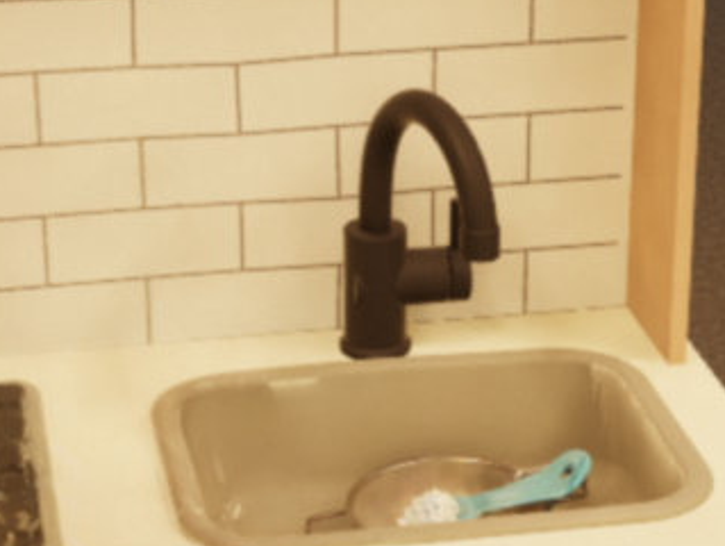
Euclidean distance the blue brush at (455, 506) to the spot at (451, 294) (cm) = 12
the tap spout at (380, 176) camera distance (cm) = 122
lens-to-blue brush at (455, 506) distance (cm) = 118
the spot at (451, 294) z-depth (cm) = 125
